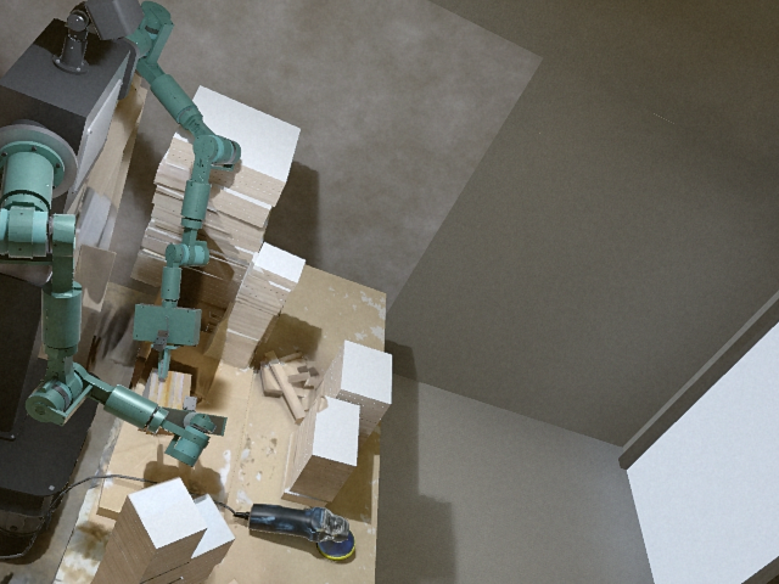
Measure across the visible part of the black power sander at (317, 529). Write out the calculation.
Real span ≈ 28.8 cm
Endpoints: (252, 505), (355, 544)
Apparent span = √((355 − 252)² + (544 − 505)²) = 110 px
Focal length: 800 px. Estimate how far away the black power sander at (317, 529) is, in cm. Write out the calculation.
Distance = focal length × real span ÷ apparent span = 800 × 28.8 ÷ 110 = 209.5 cm
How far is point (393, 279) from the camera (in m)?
3.400
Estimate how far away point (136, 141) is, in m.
2.925
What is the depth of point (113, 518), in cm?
184.4
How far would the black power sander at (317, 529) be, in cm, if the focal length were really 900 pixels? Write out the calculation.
Distance = focal length × real span ÷ apparent span = 900 × 28.8 ÷ 110 = 235.6 cm
